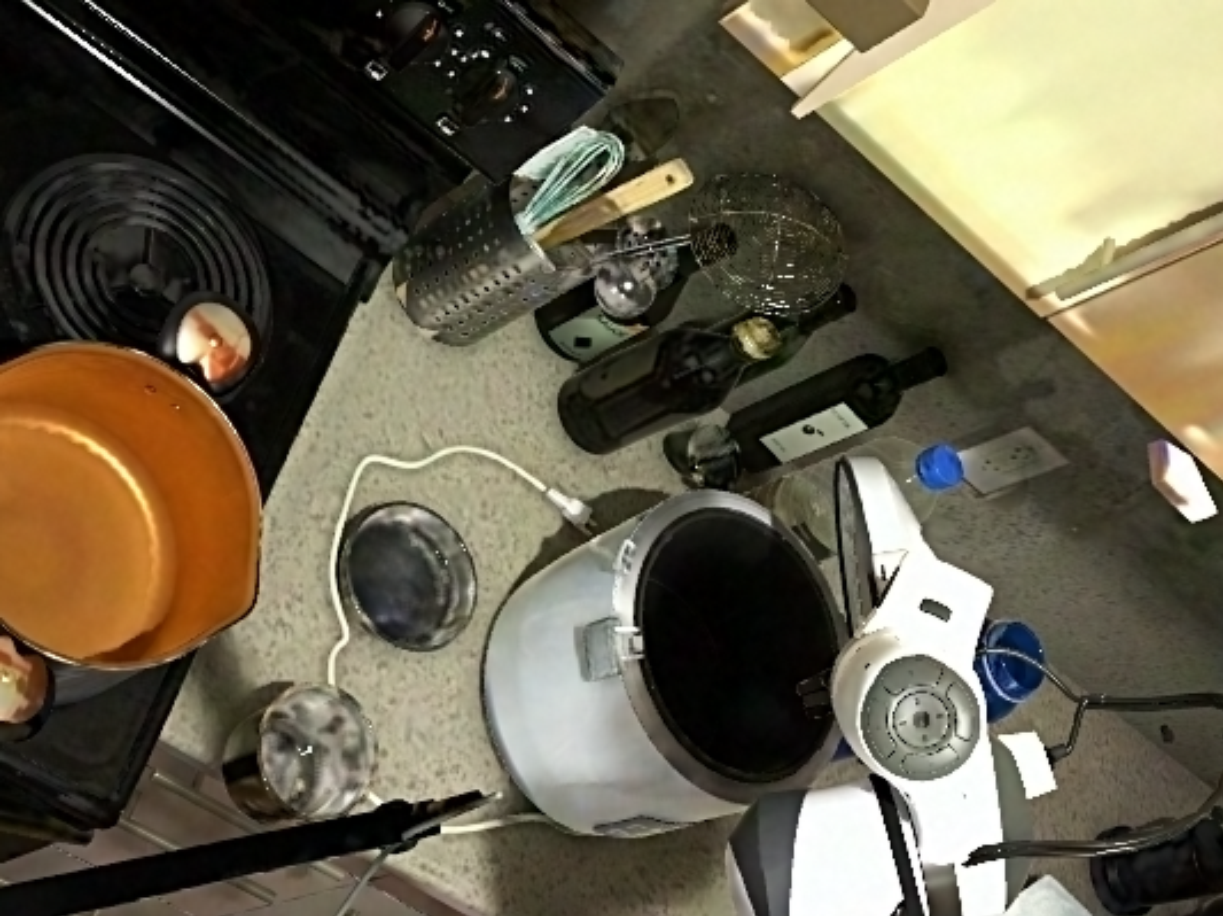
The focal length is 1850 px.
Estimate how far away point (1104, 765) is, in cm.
222.6
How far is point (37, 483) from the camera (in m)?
1.344
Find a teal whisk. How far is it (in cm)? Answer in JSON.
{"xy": [526, 219], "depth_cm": 163.6}
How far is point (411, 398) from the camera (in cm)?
167.1
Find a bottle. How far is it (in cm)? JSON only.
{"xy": [666, 389], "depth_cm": 168.7}
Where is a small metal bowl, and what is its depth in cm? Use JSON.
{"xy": [304, 770], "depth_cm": 148.1}
